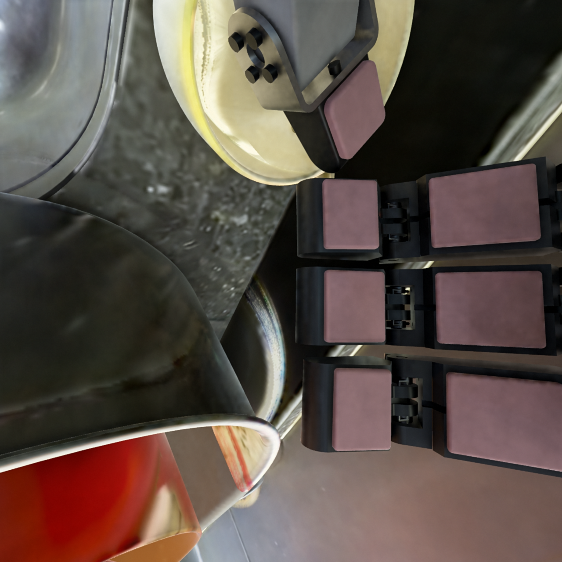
Less than 130 mm from the camera: is that where the spot at <40, 554> is?

Yes

Find the depth of the spot at <315, 445>. [millimeters]

About 90 mm

Using depth, how far is the spot at <325, 410> from the spot at <40, 554>? [millimeters]

About 87 mm

